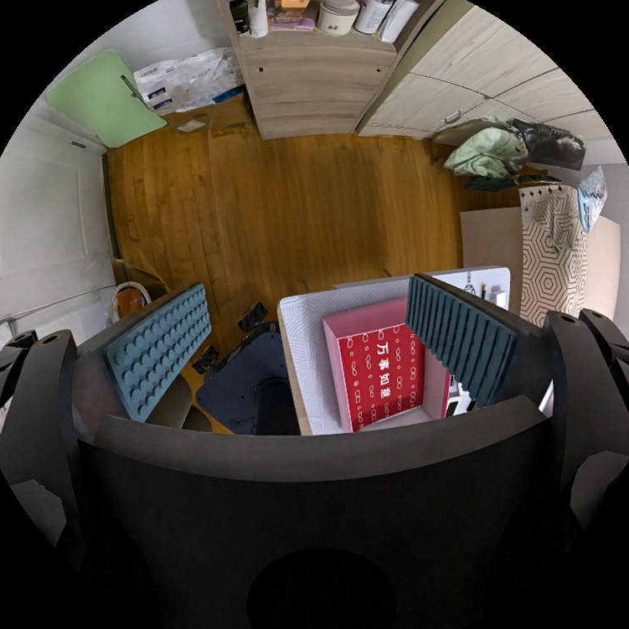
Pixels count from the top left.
From this vantage point, how far off is the pink box at (336,326), in mm? 366 mm
How far is the spot at (333,328) from where the picture was taken, in mm? 359 mm
The spot at (509,482) and the spot at (427,408): which one is nearer to the camera? The spot at (509,482)
what is distance between the pink box at (336,326) and the spot at (550,320)
[mm] 337 mm
What's the 3D distance the spot at (196,305) to the spot at (427,408), in mm? 544 mm
Which object, the spot at (443,388) or the spot at (550,320), has more distance to the camera? The spot at (443,388)
Determine whether the spot at (196,305) is located at a distance greater than 200 mm from the camera. Answer yes or no. No
What's the distance from my viewpoint to the spot at (201,529), in mm? 11 mm
